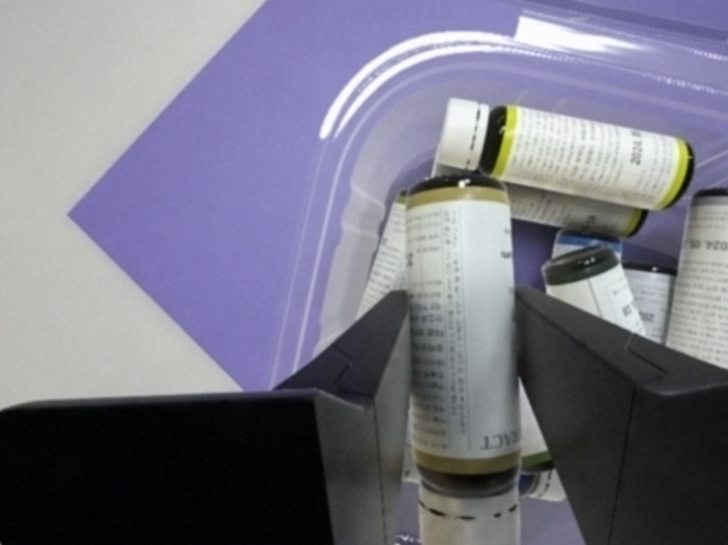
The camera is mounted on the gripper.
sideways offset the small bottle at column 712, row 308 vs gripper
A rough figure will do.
right by 3 inches
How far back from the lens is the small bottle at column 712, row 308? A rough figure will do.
approximately 6 inches
